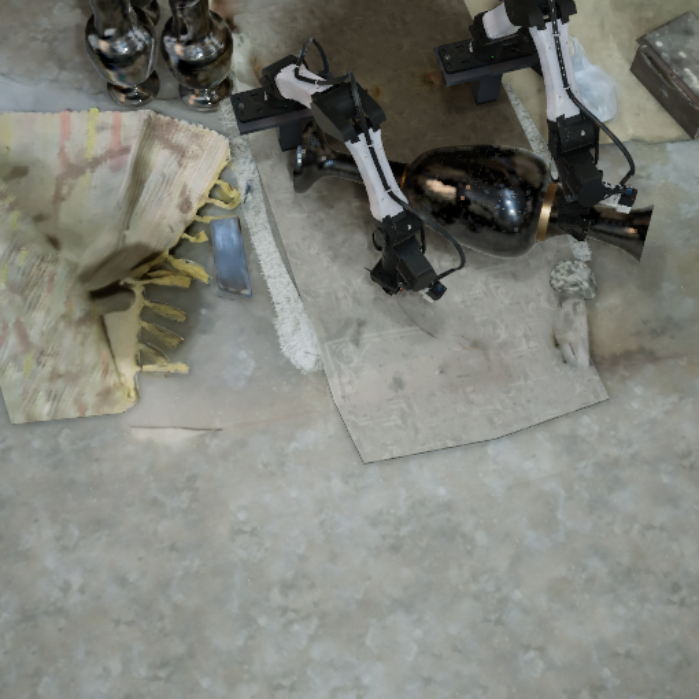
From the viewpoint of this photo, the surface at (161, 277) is 8.9 feet away.
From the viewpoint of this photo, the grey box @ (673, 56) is 9.2 feet away.
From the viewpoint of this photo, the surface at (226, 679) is 7.9 feet away.
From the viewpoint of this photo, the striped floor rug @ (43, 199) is 9.2 feet away.
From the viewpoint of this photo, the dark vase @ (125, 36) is 8.9 feet away.
